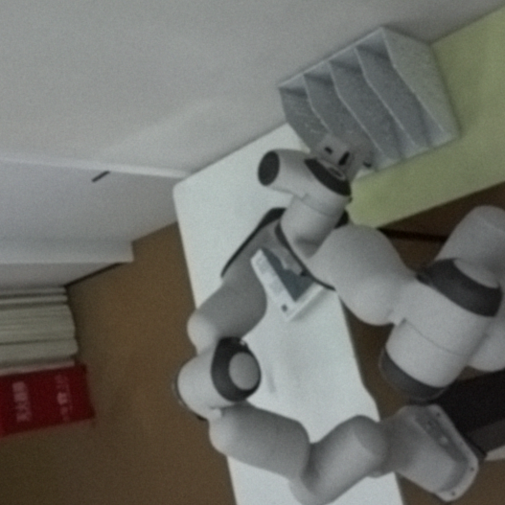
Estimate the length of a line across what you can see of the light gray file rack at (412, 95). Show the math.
Actual span ≈ 38.4 cm
Edge pixels: (296, 134), (439, 75)
Apparent span = √((439 − 296)² + (134 − 75)²) = 155 px
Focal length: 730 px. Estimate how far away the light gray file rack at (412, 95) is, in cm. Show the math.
Distance = focal length × actual span / apparent span = 730 × 38.4 / 155 = 180.9 cm
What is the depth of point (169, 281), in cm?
359.8
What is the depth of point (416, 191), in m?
1.88
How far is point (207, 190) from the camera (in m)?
2.44
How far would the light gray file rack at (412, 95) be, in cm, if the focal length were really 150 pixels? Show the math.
Distance = focal length × actual span / apparent span = 150 × 38.4 / 155 = 37.2 cm
